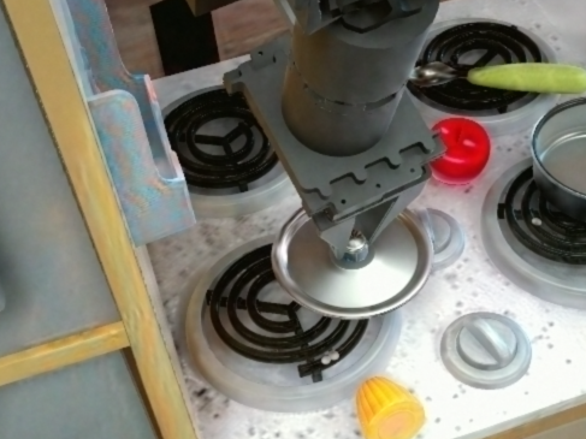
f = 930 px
> So how far away from us is the point at (359, 416) in this picture?
around 0.516 m
> How far does the green toy located at (502, 75) lie from the point of view of this shot?
around 0.680 m
> Which one's nearer, the point at (562, 398) or the point at (1, 397)?
the point at (1, 397)
> What's the camera depth reading for the point at (284, 199)?
around 0.660 m
